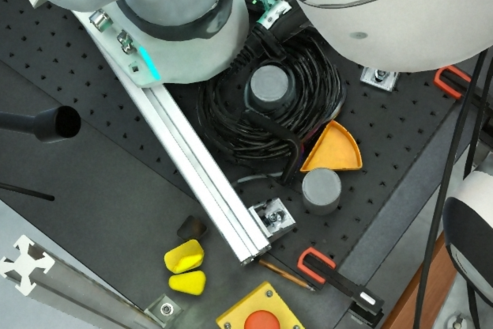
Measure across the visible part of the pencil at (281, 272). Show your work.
True size ≈ 7.3 cm
Edges: (259, 260), (316, 291)
Apparent size = √((316 - 259)² + (291 - 260)²) = 65 px
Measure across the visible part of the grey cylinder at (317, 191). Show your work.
True size ≈ 4.1 cm
Edges: (302, 191), (341, 191)
Apparent size = 341 - 302 = 39 px
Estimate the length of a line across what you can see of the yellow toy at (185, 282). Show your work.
True size ≈ 4.1 cm
Edges: (169, 282), (205, 282)
Apparent size = 205 - 169 = 36 px
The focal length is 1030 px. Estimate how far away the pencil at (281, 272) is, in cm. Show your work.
Distance = focal length × true size / apparent size = 1030 × 7.3 / 65 = 115.7 cm
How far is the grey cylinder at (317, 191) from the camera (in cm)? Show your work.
Distance = focal length × true size / apparent size = 1030 × 4.1 / 39 = 108.3 cm
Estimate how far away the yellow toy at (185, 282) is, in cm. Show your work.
Distance = focal length × true size / apparent size = 1030 × 4.1 / 36 = 117.3 cm
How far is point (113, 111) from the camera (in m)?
1.228
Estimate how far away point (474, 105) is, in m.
1.193
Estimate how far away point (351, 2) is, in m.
0.525
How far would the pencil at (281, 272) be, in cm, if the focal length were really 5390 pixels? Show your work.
Distance = focal length × true size / apparent size = 5390 × 7.3 / 65 = 605.3 cm
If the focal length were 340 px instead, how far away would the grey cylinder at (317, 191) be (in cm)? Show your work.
Distance = focal length × true size / apparent size = 340 × 4.1 / 39 = 35.7 cm
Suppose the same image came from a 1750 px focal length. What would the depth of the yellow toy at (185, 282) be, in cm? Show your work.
Distance = focal length × true size / apparent size = 1750 × 4.1 / 36 = 199.3 cm
